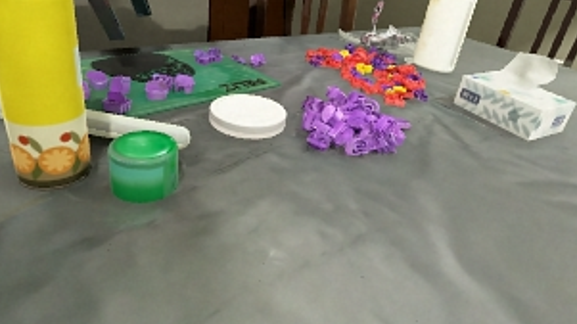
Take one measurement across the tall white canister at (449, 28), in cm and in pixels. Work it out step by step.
Physical size: about 9.6 cm
Edges: (424, 20), (465, 33)
Apparent size = sqrt((465 - 424)^2 + (33 - 20)^2) = 43 px
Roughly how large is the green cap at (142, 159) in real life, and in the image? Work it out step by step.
Physical size: about 6.8 cm
Edges: (142, 130), (142, 202)
Apparent size = 202 - 130 = 72 px
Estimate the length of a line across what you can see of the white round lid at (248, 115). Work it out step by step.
Physical size: about 9.8 cm
Edges: (209, 115), (285, 115)
Apparent size = 285 - 209 = 76 px
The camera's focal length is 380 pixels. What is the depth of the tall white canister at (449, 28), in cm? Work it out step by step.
Distance from the camera = focal length * physical size / apparent size = 380 * 9.6 / 43 = 84.8 cm
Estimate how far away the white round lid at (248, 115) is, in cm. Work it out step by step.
Distance from the camera = focal length * physical size / apparent size = 380 * 9.8 / 76 = 49.0 cm
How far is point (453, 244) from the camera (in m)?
0.354
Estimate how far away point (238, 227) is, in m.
0.328
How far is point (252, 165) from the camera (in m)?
0.416
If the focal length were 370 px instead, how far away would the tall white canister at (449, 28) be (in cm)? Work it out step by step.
Distance from the camera = focal length * physical size / apparent size = 370 * 9.6 / 43 = 82.6 cm
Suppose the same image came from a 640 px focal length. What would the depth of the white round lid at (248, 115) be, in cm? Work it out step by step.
Distance from the camera = focal length * physical size / apparent size = 640 * 9.8 / 76 = 82.5 cm
